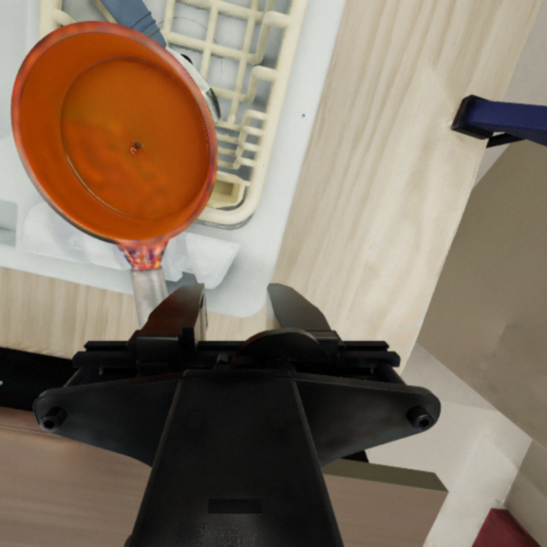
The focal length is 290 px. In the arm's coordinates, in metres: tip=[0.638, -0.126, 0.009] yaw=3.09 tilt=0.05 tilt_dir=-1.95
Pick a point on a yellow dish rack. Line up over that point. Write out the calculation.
Yellow dish rack: pixel (225, 195)
Going straight down, the gripper lands at: (236, 279)
Offset right in the image ~ -0.007 m
Offset up in the image ~ 0.055 m
Image right, in the arm's axes = (cos(yaw), sin(yaw)) = (cos(3.09), sin(3.09)) = (-0.999, 0.052)
Image up, in the arm's axes = (-sin(yaw), cos(yaw)) = (-0.052, -0.999)
Move = offset right * image right + offset up * image up = -0.007 * (-0.999, 0.052) + 0.055 * (-0.052, -0.999) = (0.004, -0.055) m
Target = tip + move = (0.638, -0.126) + (0.004, -0.055) = (0.642, -0.181) m
Length of the move = sqrt(0.004**2 + (-0.055)**2) = 0.055 m
Lined up already (within 0.02 m)? 0.055 >= 0.02, so no
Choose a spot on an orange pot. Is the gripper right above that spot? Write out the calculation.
Orange pot: pixel (150, 166)
Going straight down, the gripper lands at: (236, 279)
Offset right in the image ~ -0.047 m
Offset up in the image ~ 0.069 m
Image right, in the arm's axes = (cos(yaw), sin(yaw)) = (cos(3.09), sin(3.09)) = (-0.999, 0.052)
Image up, in the arm's axes = (-sin(yaw), cos(yaw)) = (-0.052, -0.999)
Move = offset right * image right + offset up * image up = -0.047 * (-0.999, 0.052) + 0.069 * (-0.052, -0.999) = (0.043, -0.071) m
Target = tip + move = (0.638, -0.126) + (0.043, -0.071) = (0.681, -0.197) m
Length of the move = sqrt(0.043**2 + (-0.071)**2) = 0.083 m
Lined up (within 0.02 m)? 0.083 >= 0.02, so no
